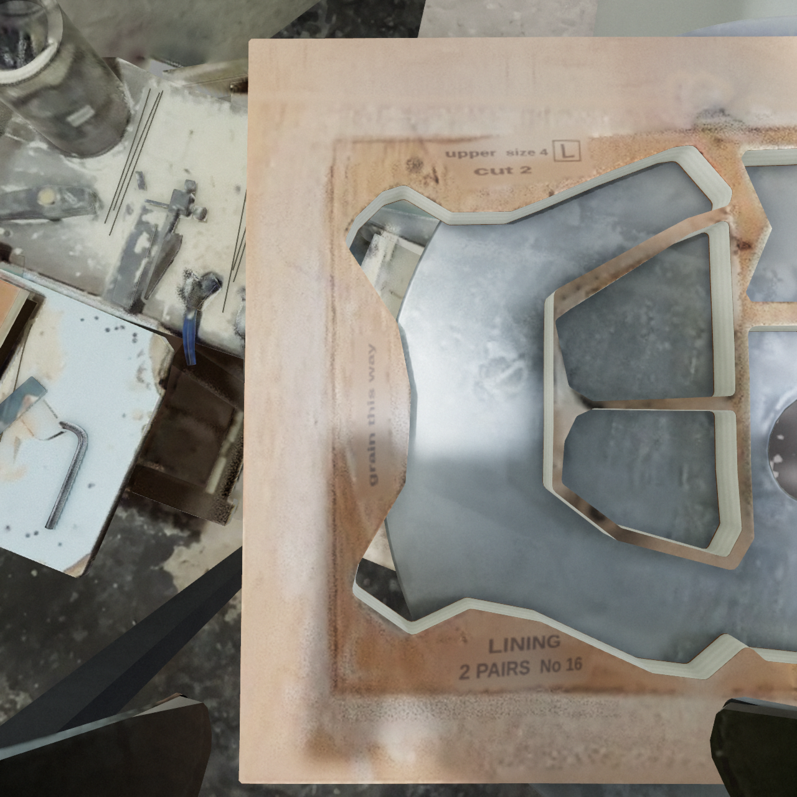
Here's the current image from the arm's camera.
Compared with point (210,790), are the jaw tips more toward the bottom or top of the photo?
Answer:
Top
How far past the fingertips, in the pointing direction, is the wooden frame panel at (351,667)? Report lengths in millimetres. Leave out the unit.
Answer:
74
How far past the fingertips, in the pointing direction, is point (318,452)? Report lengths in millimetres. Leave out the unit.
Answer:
102
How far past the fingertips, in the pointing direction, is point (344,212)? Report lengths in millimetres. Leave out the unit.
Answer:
134
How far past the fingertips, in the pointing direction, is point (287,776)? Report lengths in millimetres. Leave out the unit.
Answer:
60
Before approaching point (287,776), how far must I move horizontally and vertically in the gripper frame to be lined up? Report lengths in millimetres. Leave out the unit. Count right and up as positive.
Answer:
(-47, -104)
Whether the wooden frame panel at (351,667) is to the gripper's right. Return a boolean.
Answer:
False
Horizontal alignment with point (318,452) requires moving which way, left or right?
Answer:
left
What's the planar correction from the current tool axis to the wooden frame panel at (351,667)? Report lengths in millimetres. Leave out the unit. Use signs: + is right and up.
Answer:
(-26, -71)
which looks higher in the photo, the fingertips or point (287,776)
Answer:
The fingertips
